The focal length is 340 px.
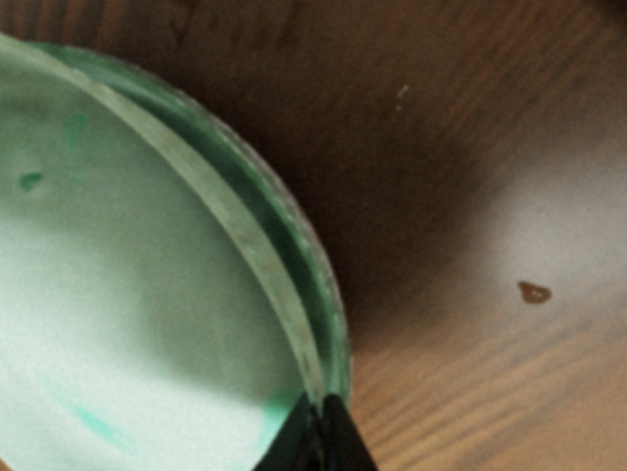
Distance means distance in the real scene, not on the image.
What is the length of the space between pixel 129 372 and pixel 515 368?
136mm

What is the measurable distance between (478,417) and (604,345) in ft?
0.152

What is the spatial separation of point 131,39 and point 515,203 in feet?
0.415

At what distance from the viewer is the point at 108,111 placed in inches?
3.67

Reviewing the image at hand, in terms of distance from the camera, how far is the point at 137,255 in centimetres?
10.6

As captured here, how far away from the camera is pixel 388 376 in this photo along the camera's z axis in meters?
0.121

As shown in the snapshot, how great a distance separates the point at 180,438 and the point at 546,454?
13.4 centimetres

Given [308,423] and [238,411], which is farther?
[238,411]

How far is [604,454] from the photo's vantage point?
0.101m

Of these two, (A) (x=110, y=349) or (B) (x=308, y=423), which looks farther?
(A) (x=110, y=349)

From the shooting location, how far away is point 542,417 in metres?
0.105

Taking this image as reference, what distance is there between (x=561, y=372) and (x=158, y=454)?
0.156 meters

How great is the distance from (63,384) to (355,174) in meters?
0.153

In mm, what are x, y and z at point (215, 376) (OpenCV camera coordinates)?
(-32, 48, 110)

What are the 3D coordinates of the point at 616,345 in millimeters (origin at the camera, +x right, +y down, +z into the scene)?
(87, 32, 91)

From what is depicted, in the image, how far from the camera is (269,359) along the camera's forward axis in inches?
3.92

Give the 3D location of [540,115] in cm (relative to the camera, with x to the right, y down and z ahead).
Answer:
(5.6, -2.8, 8.4)

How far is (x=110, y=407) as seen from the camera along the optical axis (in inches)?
5.53

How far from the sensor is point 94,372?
0.136 m

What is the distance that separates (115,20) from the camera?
11.8 cm
